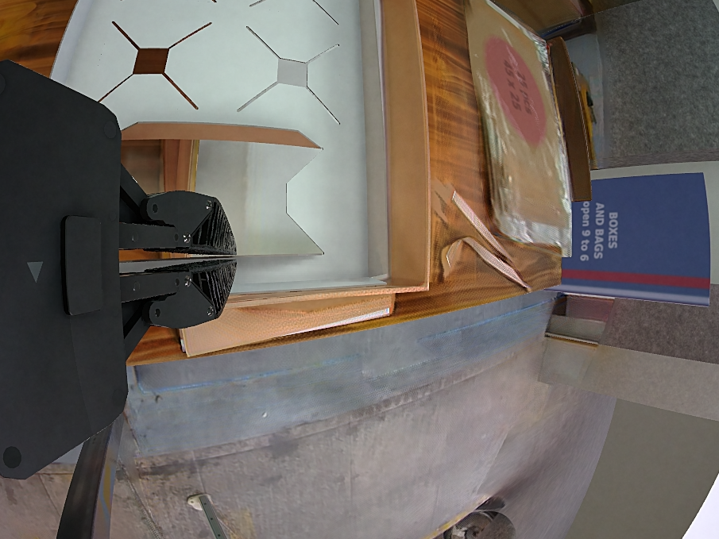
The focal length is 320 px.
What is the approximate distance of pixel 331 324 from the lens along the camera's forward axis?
1.220 feet

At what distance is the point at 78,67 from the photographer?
0.460 feet

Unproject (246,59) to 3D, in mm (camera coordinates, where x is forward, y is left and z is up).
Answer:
(208, 86, 167)

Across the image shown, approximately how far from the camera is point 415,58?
0.363 m

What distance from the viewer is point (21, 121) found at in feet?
0.102

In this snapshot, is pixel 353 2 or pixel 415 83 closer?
pixel 353 2

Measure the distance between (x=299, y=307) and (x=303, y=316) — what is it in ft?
0.036

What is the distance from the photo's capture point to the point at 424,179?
366mm

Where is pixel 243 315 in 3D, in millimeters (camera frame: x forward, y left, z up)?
(311, 117, -47)

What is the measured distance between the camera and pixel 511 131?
0.570 meters

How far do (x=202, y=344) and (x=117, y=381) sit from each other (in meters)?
0.250

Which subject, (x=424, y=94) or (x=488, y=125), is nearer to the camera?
(x=424, y=94)

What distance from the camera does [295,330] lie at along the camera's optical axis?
34.3 centimetres

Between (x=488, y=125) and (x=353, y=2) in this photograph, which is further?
(x=488, y=125)

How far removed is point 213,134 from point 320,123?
3.49 inches

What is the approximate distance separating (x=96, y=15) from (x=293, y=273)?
27.9 cm

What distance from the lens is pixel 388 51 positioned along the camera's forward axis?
1.300 feet
